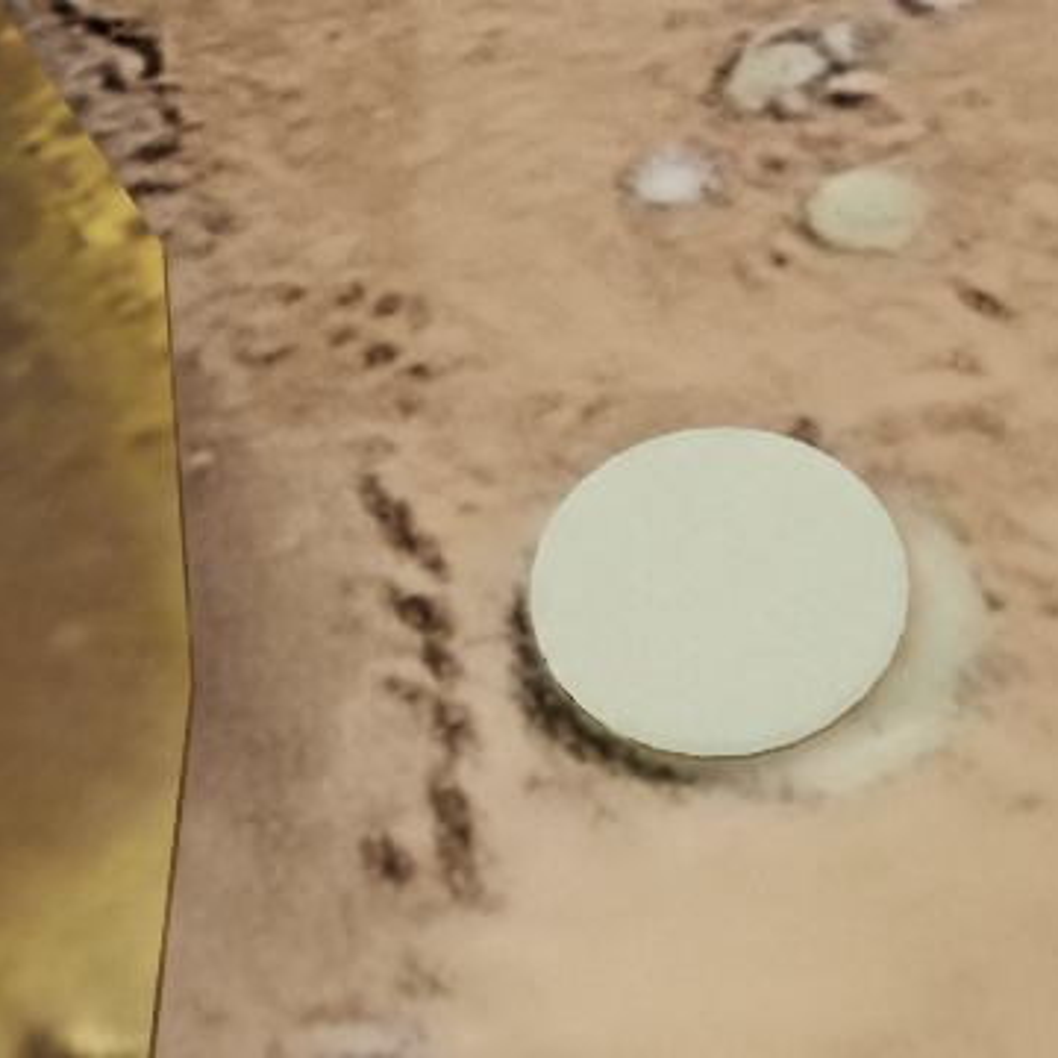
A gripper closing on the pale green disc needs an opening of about 0.034 m.
